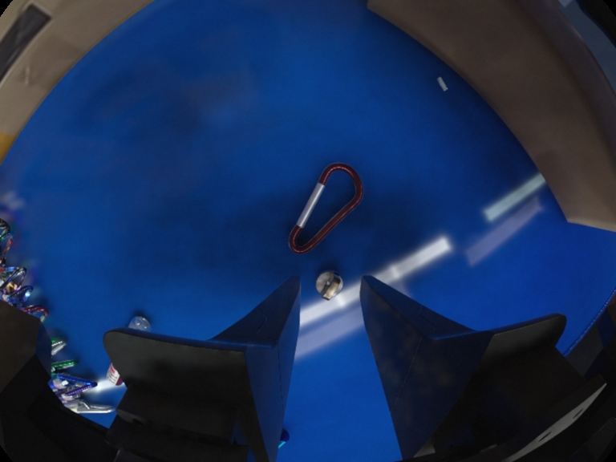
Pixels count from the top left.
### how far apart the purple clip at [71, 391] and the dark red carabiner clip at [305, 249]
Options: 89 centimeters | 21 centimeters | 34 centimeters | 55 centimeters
21 centimeters

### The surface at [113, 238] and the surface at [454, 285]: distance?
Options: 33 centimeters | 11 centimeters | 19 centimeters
19 centimeters

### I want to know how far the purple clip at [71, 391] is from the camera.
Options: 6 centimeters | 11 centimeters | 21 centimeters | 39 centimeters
11 centimeters

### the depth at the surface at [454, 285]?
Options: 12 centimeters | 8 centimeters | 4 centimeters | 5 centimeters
12 centimeters

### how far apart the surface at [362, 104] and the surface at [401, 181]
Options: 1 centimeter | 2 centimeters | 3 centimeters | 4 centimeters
4 centimeters

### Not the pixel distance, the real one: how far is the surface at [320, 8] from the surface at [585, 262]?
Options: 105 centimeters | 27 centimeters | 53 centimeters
27 centimeters

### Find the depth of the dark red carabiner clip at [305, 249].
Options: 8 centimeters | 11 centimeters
11 centimeters

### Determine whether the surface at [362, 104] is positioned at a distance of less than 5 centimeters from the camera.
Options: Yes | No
No

